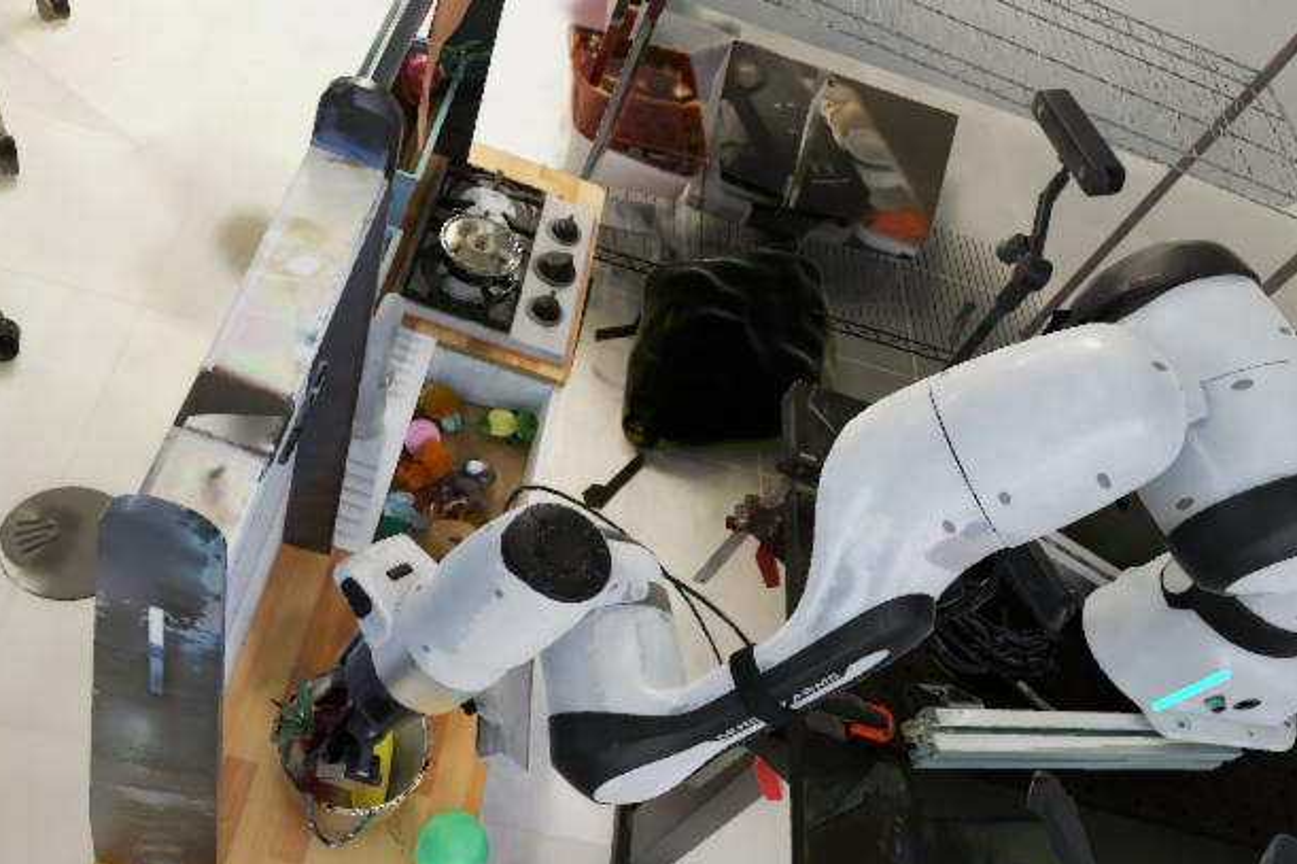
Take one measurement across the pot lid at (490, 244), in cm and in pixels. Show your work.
Physical size ≈ 9.8 cm
Endpoints: (442, 244), (519, 244)
Size in pixels = 519 - 442 = 77 px
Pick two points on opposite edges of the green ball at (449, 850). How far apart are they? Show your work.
Physical size ≈ 6.2 cm
Endpoints: (413, 850), (488, 850)
Size in pixels = 488 - 413 = 75 px
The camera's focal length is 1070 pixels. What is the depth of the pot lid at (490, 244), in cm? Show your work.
Distance from the camera = focal length · physical size / size in pixels = 1070 · 9.8 / 77 = 136.2 cm
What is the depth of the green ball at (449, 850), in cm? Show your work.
Distance from the camera = focal length · physical size / size in pixels = 1070 · 6.2 / 75 = 88.5 cm
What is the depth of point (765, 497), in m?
1.134
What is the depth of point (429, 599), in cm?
69.0
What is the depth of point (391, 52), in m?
0.692
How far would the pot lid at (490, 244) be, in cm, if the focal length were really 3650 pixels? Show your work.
Distance from the camera = focal length · physical size / size in pixels = 3650 · 9.8 / 77 = 464.5 cm
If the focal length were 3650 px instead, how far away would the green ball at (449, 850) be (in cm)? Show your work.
Distance from the camera = focal length · physical size / size in pixels = 3650 · 6.2 / 75 = 301.7 cm
